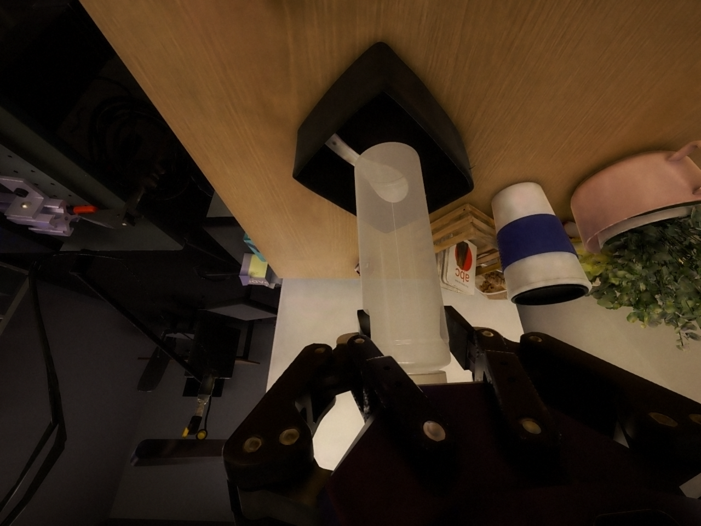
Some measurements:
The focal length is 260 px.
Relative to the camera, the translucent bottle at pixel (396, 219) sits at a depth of 15.9 cm.
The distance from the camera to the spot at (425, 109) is 23.3 cm.
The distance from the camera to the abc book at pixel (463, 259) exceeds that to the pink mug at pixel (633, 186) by 17.8 cm.
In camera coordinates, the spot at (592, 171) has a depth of 35.1 cm.
